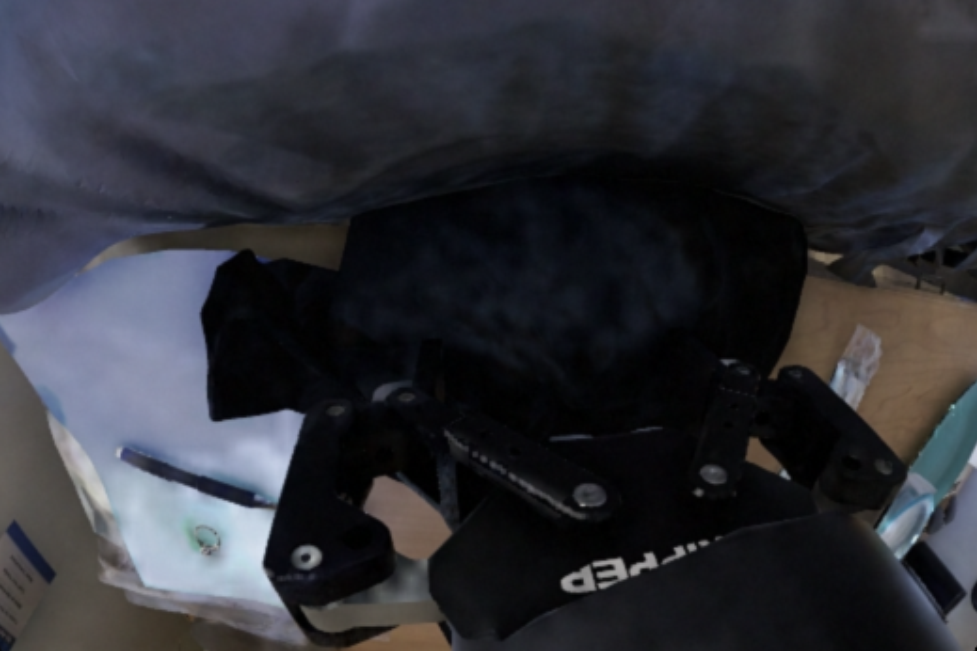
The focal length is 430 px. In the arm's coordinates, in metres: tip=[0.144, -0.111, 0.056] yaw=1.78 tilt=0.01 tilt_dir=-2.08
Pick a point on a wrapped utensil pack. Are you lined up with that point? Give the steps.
Wrapped utensil pack: pixel (859, 371)
Spot straight below the gripper: (535, 305)
Offset right in the picture ≈ 0.257 m
Offset up in the picture ≈ -0.064 m
Picture right, in the arm's axes = (cos(yaw), sin(yaw)) = (cos(1.78), sin(1.78)) = (-0.208, 0.978)
Picture up, in the arm's axes = (-sin(yaw), cos(yaw)) = (-0.978, -0.208)
Move = offset right × picture right + offset up × picture up = 0.257 × (-0.208, 0.978) + (-0.064) × (-0.978, -0.208) = (0.009, 0.265) m
New position = tip + move = (0.144, -0.111) + (0.009, 0.265) = (0.153, 0.154) m
Distance to move = √(0.009² + 0.265²) = 0.265 m
Lined up (within 0.02 m)? 0.265 ≥ 0.02, so no
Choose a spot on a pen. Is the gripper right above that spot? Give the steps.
Pen: pixel (236, 493)
Spot straight below the gripper: (535, 305)
Offset right in the picture ≈ -0.179 m
Offset up in the picture ≈ -0.106 m
Picture right, in the arm's axes = (cos(yaw), sin(yaw)) = (cos(1.78), sin(1.78)) = (-0.208, 0.978)
Picture up, in the arm's axes = (-sin(yaw), cos(yaw)) = (-0.978, -0.208)
Move = offset right × picture right + offset up × picture up = -0.179 × (-0.208, 0.978) + (-0.106) × (-0.978, -0.208) = (0.141, -0.153) m
New position = tip + move = (0.144, -0.111) + (0.141, -0.153) = (0.285, -0.264) m
Distance to move = √(0.141² + (-0.153)²) = 0.208 m
Lined up (within 0.02 m)? 0.208 ≥ 0.02, so no
